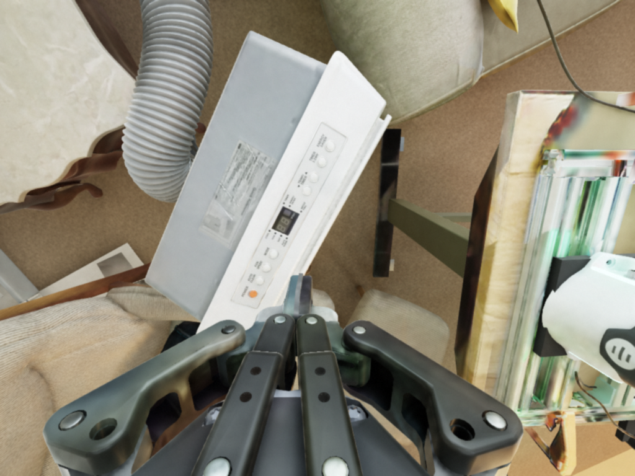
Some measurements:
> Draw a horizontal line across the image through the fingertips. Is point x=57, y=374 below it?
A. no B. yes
B
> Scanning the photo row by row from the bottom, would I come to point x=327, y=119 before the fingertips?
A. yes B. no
B
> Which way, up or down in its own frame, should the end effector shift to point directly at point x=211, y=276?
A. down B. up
A
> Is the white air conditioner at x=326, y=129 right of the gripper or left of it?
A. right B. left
A
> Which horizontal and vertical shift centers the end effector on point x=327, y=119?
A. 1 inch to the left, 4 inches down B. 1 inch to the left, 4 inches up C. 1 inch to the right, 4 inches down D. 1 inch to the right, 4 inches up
D
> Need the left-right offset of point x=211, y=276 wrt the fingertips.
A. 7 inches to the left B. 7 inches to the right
A
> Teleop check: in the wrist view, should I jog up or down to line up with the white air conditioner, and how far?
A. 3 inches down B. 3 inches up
B
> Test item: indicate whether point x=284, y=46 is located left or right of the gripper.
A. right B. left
B
